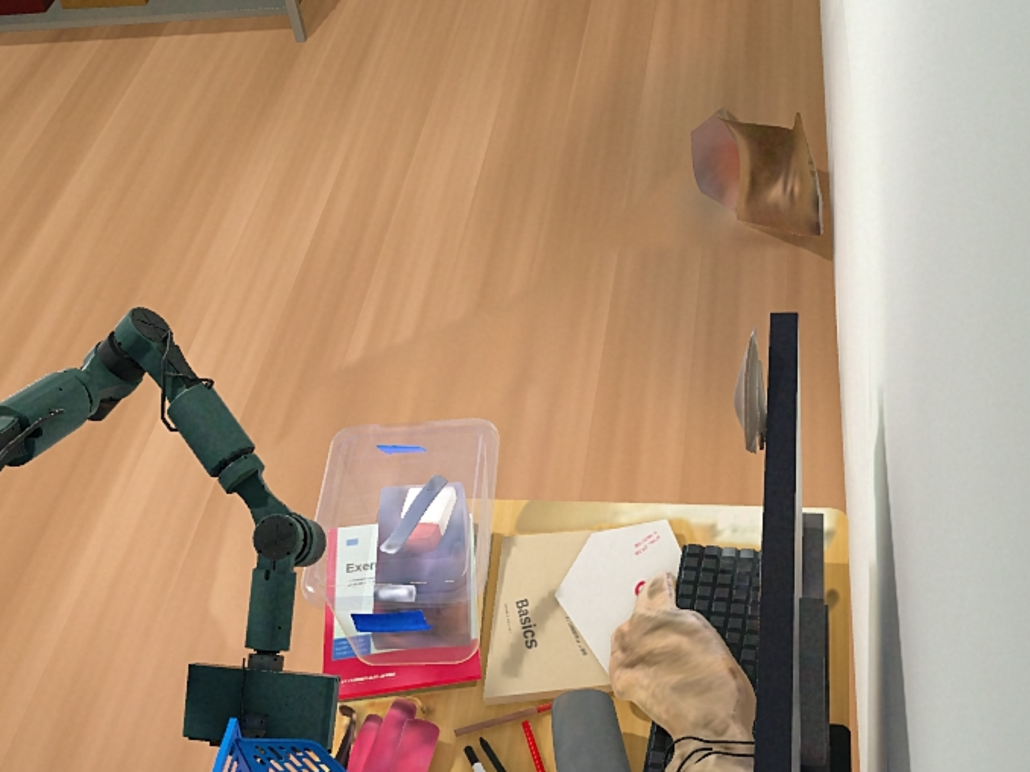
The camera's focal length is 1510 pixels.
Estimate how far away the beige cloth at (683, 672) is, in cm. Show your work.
Real size ≈ 12.0 cm
Endpoints: (639, 707), (724, 642)
Apparent size = √((724 - 639)² + (707 - 642)²) = 107 px
Depth = focal length × real size / apparent size = 1510 × 12.0 / 107 = 169.3 cm
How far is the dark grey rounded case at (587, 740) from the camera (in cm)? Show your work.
Real size ≈ 7.3 cm
Endpoints: (553, 746), (621, 735)
Apparent size = √((621 - 553)² + (746 - 735)²) = 69 px
Depth = focal length × real size / apparent size = 1510 × 7.3 / 69 = 159.8 cm
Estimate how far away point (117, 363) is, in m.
1.68
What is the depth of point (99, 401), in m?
1.71
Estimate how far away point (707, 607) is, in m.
1.74
